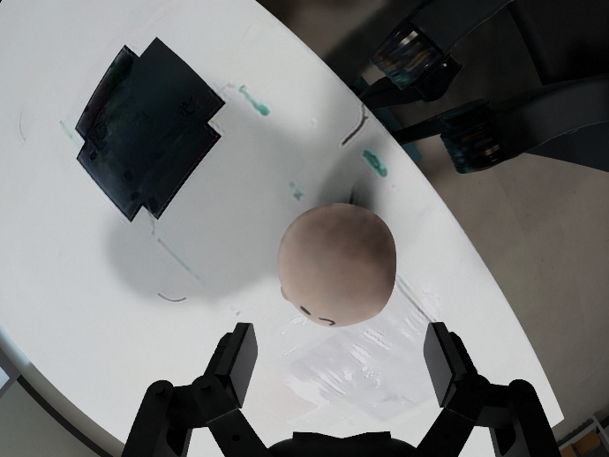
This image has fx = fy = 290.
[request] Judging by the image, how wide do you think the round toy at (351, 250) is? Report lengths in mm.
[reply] 80 millimeters.
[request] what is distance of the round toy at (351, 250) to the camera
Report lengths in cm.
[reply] 17.7 centimeters.
